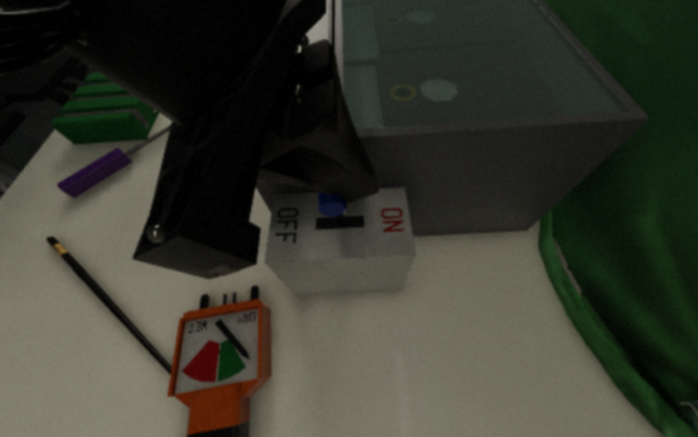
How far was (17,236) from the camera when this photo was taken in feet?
1.053

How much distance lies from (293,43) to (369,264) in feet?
0.480

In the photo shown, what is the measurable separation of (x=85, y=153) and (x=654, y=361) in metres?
0.678

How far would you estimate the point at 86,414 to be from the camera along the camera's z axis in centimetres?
22.3

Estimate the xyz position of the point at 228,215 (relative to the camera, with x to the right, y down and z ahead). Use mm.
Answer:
(-28, -1, 61)

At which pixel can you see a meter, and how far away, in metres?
[208,375], 0.212 metres

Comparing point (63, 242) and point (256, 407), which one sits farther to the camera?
point (63, 242)

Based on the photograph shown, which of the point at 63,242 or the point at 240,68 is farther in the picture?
the point at 63,242

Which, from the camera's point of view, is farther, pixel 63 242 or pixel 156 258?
pixel 63 242

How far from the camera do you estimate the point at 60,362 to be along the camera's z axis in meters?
0.245

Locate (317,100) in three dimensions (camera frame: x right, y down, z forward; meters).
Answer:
(-0.011, -0.042, 0.094)

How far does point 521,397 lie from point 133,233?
1.380 ft

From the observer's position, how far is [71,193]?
0.337 metres

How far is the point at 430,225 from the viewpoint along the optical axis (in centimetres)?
26.5

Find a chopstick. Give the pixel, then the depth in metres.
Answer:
(78, 272), 0.282 metres

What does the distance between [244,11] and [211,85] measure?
0.066 ft

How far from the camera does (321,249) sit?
187 millimetres

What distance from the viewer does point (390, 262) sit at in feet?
0.626

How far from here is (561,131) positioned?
0.164 meters
